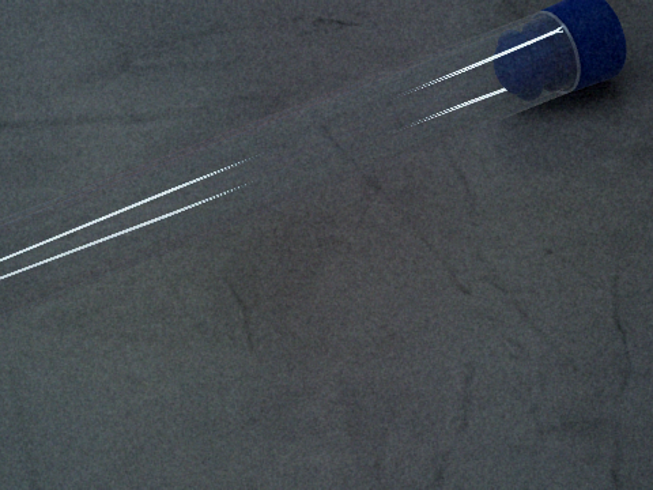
What is the depth value of the spot at pixel (468, 279)?
=> The spot at pixel (468, 279) sits about 44.1 cm away.
Figure out the depth difference between the spot at pixel (25, 63) and the closer spot at pixel (387, 342)
=> Roughly 7.6 cm farther from the camera.
From the camera, how far is the spot at pixel (527, 255)?
=> Roughly 44.6 cm.
Please tell me the depth of the spot at pixel (72, 166) as seen from the camera.
=> 47.5 cm from the camera.
